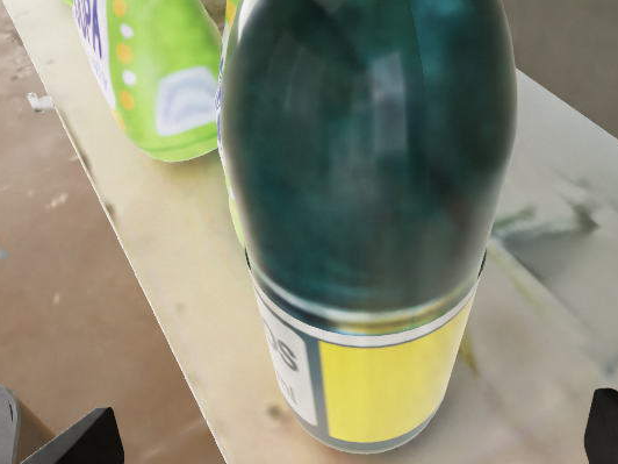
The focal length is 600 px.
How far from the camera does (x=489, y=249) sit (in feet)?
1.053

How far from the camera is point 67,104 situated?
16.68 inches

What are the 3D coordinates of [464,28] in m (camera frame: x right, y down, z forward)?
(0.030, -0.039, 0.116)

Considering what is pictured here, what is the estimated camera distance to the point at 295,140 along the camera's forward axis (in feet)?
0.410

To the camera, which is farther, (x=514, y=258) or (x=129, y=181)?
(x=129, y=181)

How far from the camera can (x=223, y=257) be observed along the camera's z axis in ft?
1.078

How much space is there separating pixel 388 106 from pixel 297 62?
0.064 feet

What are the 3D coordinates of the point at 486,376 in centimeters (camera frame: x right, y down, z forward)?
(8.1, 6.6, 27.5)

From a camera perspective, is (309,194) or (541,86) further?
(541,86)

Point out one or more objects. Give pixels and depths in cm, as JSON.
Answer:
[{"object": "dark green bottle", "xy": [350, 98], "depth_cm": 11.6}]

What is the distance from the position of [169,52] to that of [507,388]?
9.22 inches

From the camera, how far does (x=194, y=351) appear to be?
0.293 metres

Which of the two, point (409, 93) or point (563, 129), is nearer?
point (409, 93)

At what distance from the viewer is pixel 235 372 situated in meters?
0.284

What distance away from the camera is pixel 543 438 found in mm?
256

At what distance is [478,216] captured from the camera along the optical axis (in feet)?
0.476

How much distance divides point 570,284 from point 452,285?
169 mm

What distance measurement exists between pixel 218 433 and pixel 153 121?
0.558 ft
